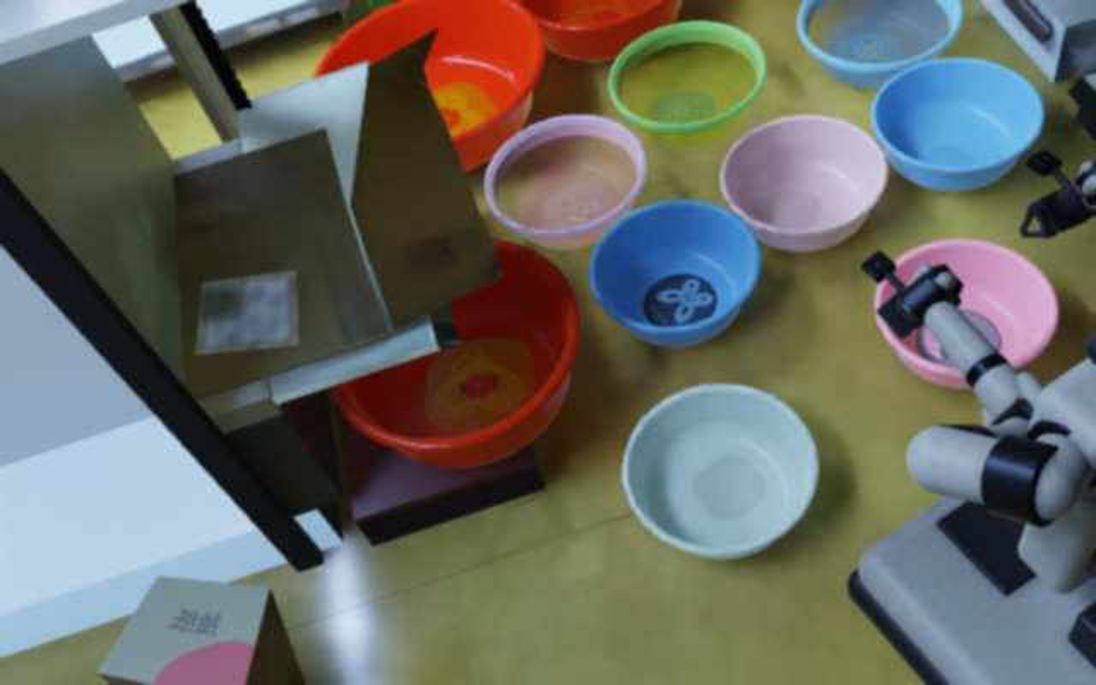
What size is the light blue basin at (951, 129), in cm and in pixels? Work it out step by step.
Physical span ≈ 34.0 cm
Opposite edges: (872, 125), (1042, 125)
Apparent span = 1042 − 872 = 170 px
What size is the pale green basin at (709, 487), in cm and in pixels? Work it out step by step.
Physical span ≈ 34.3 cm
Opposite edges: (630, 439), (811, 500)
Apparent span = √((811 − 630)² + (500 − 439)²) = 191 px
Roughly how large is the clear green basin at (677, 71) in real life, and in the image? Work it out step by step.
Physical span ≈ 35.4 cm
Opposite edges: (638, 130), (739, 29)
Apparent span = √((739 − 638)² + (130 − 29)²) = 143 px
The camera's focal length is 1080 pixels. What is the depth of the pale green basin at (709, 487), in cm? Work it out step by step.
Depth = focal length × physical span / apparent span = 1080 × 34.3 / 191 = 193.9 cm
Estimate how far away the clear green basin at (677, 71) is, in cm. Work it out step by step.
Depth = focal length × physical span / apparent span = 1080 × 35.4 / 143 = 267.4 cm
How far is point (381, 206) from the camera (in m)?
1.936
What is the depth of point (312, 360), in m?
1.766
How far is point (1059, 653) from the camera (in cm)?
155.7
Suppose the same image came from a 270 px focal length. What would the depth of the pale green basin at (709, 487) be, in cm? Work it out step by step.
Depth = focal length × physical span / apparent span = 270 × 34.3 / 191 = 48.5 cm
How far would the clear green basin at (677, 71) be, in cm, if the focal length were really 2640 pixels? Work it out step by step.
Depth = focal length × physical span / apparent span = 2640 × 35.4 / 143 = 653.5 cm
